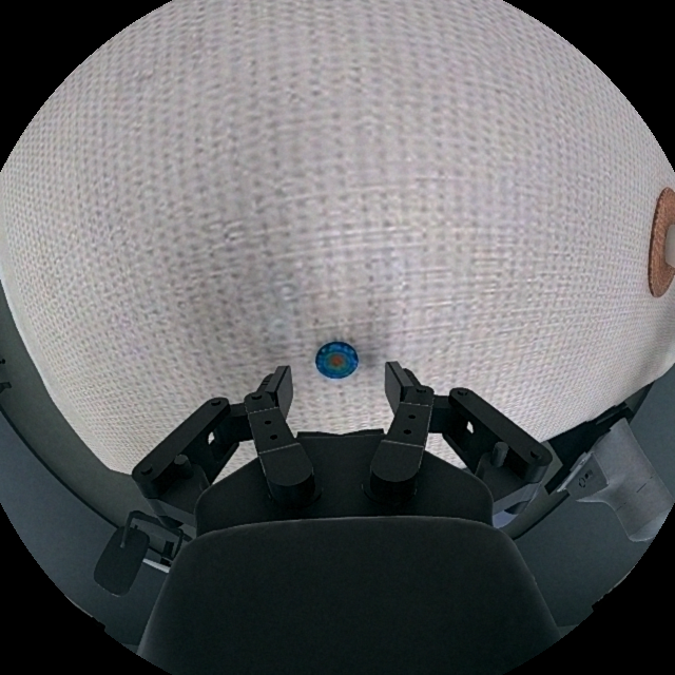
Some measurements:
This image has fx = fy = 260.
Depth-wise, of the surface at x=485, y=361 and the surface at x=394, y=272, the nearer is the surface at x=394, y=272.
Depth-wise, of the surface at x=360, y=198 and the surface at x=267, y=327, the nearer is the surface at x=360, y=198.
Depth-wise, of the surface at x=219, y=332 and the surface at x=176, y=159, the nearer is the surface at x=176, y=159.
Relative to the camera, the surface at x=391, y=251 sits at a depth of 142 mm.
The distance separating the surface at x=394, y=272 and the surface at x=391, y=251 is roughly 13 mm.
